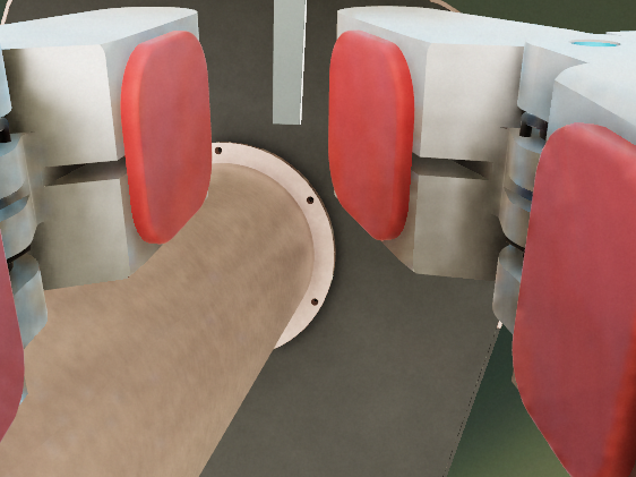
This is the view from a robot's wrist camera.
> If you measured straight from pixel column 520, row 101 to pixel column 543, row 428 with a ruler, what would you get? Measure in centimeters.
~4.0 centimeters
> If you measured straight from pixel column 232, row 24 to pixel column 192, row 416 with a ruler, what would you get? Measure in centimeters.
~40.8 centimeters
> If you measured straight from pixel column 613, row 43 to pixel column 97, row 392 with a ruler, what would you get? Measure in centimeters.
~17.8 centimeters
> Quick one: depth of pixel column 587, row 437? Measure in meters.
Close to 0.062 meters.
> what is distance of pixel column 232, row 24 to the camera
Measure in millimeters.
Roughly 600 millimeters from the viewpoint.
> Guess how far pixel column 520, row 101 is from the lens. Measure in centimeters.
Roughly 8.9 centimeters.
